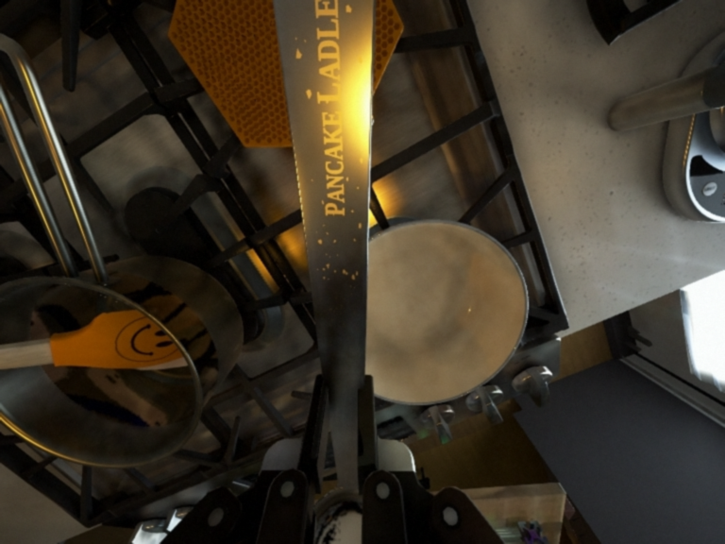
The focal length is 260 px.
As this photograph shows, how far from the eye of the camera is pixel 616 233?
0.314m

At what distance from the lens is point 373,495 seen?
74 mm

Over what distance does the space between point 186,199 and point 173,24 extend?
0.459 feet

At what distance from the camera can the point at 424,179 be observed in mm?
324

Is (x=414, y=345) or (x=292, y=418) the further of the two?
(x=292, y=418)

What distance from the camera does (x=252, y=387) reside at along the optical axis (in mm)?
324

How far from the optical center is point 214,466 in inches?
14.38

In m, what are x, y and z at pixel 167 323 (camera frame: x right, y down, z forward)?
(-0.144, 0.038, 0.189)

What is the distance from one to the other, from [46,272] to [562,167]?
1.928 feet

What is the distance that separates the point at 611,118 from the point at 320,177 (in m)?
0.370

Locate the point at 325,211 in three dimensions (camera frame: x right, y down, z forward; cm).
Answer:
(-1.0, -1.7, 7.1)

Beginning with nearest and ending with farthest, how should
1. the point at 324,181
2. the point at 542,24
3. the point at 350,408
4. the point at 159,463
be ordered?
the point at 324,181 < the point at 350,408 < the point at 542,24 < the point at 159,463

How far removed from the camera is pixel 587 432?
1.187 m

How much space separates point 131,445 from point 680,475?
5.457 ft

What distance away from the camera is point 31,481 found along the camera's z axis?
0.373 meters

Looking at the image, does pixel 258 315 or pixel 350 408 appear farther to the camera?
pixel 258 315

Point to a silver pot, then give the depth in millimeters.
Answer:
(97,404), 254 millimeters

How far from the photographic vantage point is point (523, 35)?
10.03 inches
